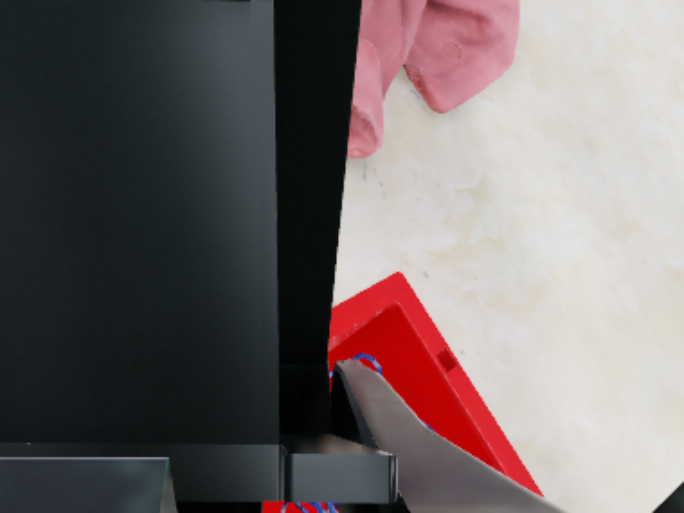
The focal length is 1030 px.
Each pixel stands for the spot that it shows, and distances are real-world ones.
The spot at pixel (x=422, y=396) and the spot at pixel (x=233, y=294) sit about 26.1 cm from each other.
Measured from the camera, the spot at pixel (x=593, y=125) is 58.5 cm away.
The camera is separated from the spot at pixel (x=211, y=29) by 8.5 cm.
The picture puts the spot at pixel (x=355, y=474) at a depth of 8.2 cm.
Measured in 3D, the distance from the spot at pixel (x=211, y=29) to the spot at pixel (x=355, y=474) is 3.8 cm.
